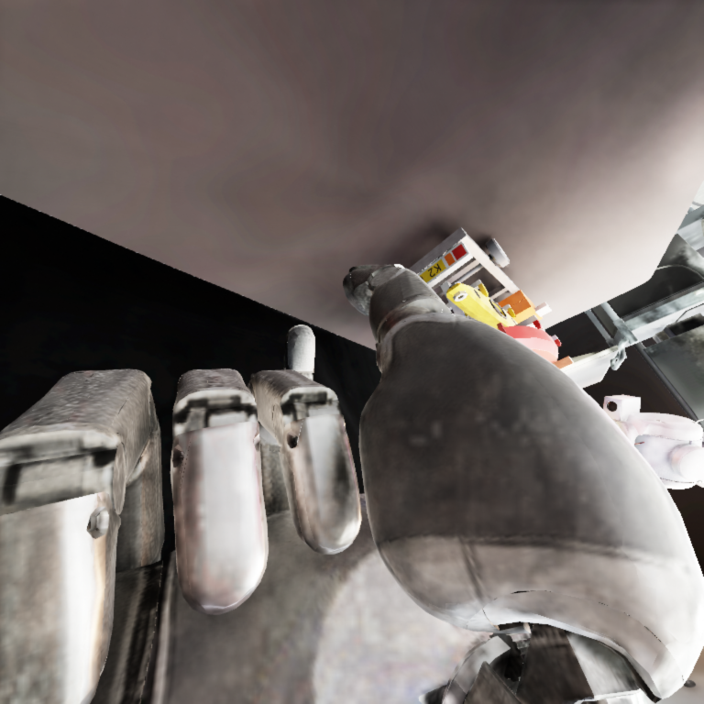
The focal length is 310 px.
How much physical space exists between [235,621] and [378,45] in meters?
0.316

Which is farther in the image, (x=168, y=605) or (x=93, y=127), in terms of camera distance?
(x=93, y=127)

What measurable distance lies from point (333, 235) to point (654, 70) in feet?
1.141

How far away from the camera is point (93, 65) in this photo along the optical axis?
0.189 m

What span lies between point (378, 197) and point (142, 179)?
21.8 centimetres

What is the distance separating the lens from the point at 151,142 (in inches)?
9.12

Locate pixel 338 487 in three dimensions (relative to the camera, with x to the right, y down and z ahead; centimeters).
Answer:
(-0.3, 2.7, 6.2)

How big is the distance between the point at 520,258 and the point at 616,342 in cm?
149.0

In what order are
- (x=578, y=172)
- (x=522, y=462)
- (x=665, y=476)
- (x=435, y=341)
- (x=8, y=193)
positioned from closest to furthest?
(x=522, y=462) → (x=435, y=341) → (x=8, y=193) → (x=578, y=172) → (x=665, y=476)

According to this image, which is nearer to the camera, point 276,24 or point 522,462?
point 522,462

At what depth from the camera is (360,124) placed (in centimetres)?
26.2

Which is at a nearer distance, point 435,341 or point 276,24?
point 435,341

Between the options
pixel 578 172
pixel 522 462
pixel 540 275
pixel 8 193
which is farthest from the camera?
pixel 540 275

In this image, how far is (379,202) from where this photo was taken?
1.111ft

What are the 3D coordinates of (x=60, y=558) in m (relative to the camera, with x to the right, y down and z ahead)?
(-0.034, 0.024, 0.035)

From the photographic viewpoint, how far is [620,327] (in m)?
1.339

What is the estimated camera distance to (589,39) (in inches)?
10.07

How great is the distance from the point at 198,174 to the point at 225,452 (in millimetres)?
290

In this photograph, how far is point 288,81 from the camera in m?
0.223

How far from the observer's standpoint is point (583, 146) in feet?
1.151

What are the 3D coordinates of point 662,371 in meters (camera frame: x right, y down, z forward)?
(1.349, 0.086, 1.331)

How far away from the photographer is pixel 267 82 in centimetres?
22.0

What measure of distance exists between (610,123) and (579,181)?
0.071m
